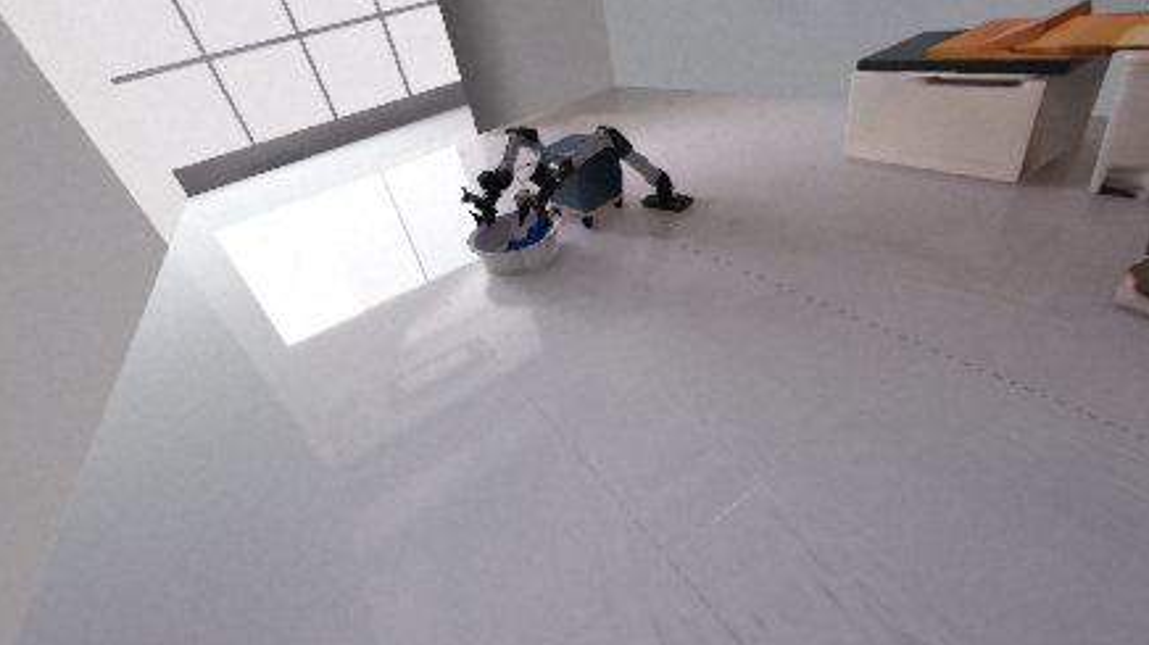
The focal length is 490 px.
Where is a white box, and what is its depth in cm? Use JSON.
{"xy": [944, 125], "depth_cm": 174.2}
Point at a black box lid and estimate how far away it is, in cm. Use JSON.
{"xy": [913, 53], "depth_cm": 182.2}
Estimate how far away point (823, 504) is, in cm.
89.5
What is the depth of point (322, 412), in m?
1.427
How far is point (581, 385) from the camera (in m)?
1.289
